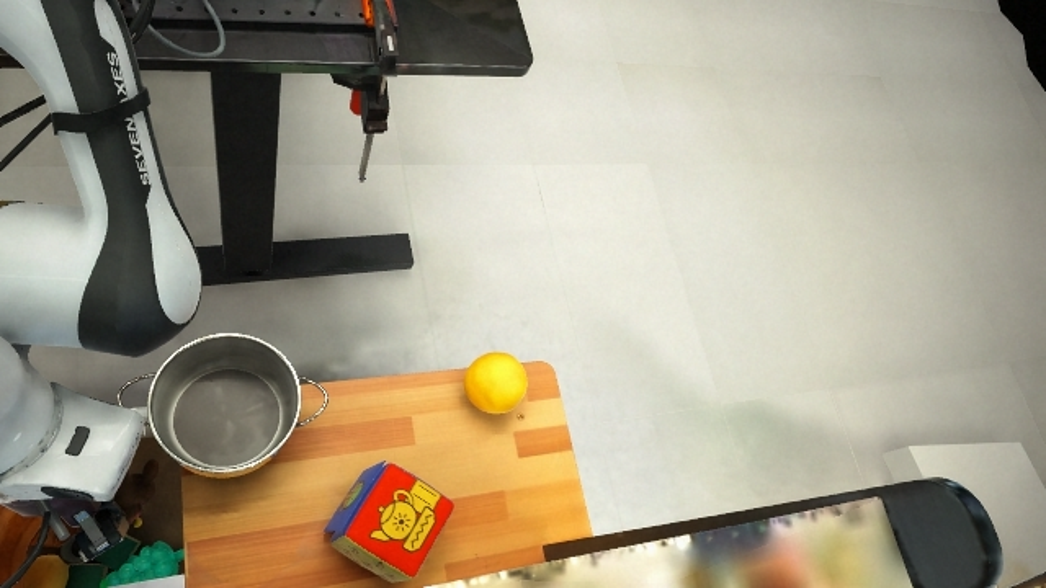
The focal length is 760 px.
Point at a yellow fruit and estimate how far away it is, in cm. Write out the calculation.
Pixel: (486, 389)
Edge pixels: (474, 360), (518, 404)
Apparent size = sqrt((518 - 474)**2 + (404 - 360)**2) = 62 px
True size ~ 6.6 cm
Depth = focal length * true size / apparent size = 760 * 6.6 / 62 = 80.9 cm
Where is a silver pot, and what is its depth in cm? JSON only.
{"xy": [245, 392], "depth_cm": 75.0}
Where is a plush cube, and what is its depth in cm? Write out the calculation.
Pixel: (406, 523)
Edge pixels: (362, 566), (415, 477)
Apparent size = sqrt((415 - 362)**2 + (566 - 477)**2) = 104 px
True size ~ 9.6 cm
Depth = focal length * true size / apparent size = 760 * 9.6 / 104 = 70.2 cm
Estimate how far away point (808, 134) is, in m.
2.052
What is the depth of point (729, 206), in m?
1.854
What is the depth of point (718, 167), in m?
1.894
